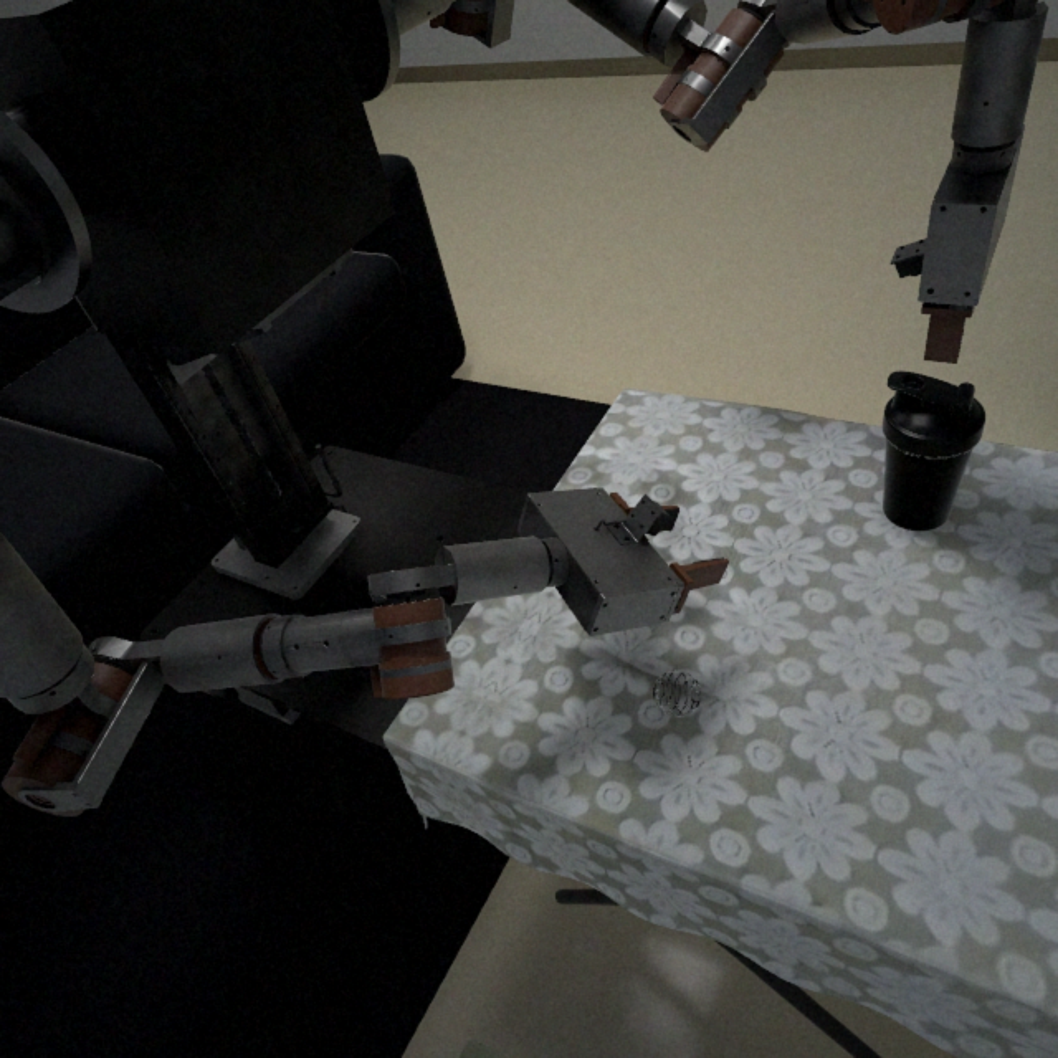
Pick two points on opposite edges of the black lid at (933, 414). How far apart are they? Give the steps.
Actual span: about 7.5 cm
Opposite edges: (927, 457), (939, 380)
Span in the image = sqrt((939 - 927)^2 + (457 - 380)^2) = 78 px
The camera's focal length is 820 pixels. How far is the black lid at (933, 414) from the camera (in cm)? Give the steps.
Distance from the camera = focal length * actual span / span in the image = 820 * 7.5 / 78 = 78.8 cm
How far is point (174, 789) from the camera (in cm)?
148.5
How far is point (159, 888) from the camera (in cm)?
135.3
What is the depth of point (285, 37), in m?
0.735
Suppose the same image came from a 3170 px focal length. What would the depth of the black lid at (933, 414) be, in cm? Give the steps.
Distance from the camera = focal length * actual span / span in the image = 3170 * 7.5 / 78 = 304.8 cm
